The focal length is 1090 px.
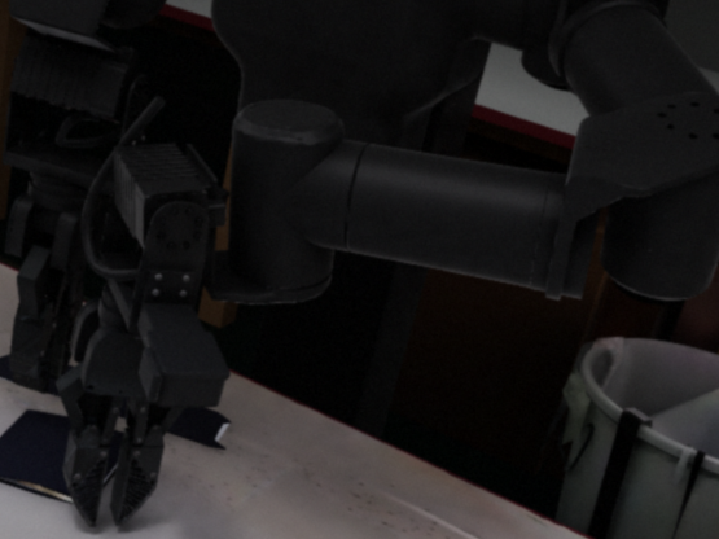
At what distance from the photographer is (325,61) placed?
1.021 m

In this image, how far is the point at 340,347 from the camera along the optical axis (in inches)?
51.48

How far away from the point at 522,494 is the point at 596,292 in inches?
20.75

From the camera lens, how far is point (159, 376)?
0.623 metres

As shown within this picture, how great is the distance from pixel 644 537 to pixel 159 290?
4.860 ft

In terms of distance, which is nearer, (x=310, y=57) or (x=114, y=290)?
(x=114, y=290)

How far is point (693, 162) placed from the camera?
656 millimetres

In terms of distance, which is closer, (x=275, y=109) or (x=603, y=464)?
(x=275, y=109)

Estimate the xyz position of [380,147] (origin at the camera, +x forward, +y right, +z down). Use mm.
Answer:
(724, 14, -81)

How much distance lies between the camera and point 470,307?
273.5 cm

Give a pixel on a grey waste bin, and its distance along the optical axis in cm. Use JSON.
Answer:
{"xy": [684, 419], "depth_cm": 216.4}

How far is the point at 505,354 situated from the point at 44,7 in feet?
6.883

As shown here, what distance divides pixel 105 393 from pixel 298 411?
0.330 metres

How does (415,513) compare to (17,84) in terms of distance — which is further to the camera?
(415,513)

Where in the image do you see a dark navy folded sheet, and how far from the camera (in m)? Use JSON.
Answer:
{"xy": [31, 438], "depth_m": 0.875}

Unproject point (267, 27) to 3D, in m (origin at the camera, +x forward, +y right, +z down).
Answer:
(1.034, -0.087, -0.229)

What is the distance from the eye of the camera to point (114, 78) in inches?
31.04

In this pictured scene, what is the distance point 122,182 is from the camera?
2.340 feet

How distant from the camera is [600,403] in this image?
1.962 meters
